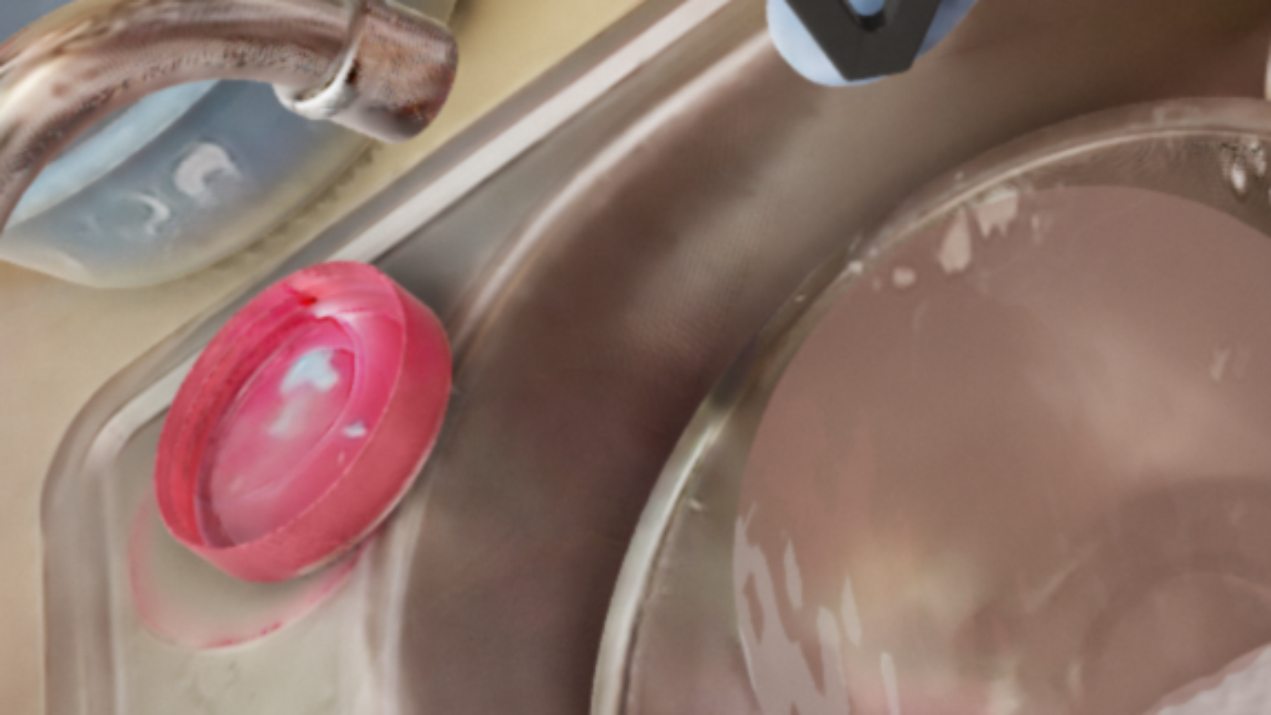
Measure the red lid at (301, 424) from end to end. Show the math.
Actual size ≈ 8.6 cm
Edges: (202, 557), (404, 288)
Apparent size = sqrt((404 - 202)^2 + (557 - 288)^2) = 336 px
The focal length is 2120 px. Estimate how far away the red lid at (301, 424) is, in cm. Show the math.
Distance = focal length * actual size / apparent size = 2120 * 8.6 / 336 = 54.3 cm
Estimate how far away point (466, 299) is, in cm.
59.0
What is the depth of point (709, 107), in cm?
59.9
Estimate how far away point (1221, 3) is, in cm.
63.1
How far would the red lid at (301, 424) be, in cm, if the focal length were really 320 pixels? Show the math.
Distance = focal length * actual size / apparent size = 320 * 8.6 / 336 = 8.2 cm
